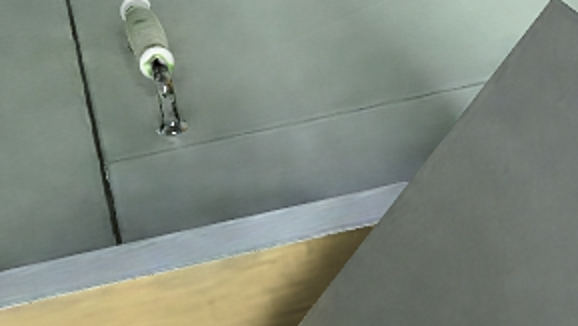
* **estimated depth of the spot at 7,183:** 65 cm
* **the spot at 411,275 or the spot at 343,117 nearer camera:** The spot at 411,275
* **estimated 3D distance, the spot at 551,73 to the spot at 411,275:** 7 cm
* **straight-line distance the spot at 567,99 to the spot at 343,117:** 26 cm
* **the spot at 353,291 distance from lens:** 45 cm
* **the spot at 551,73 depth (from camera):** 42 cm
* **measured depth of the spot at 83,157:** 67 cm
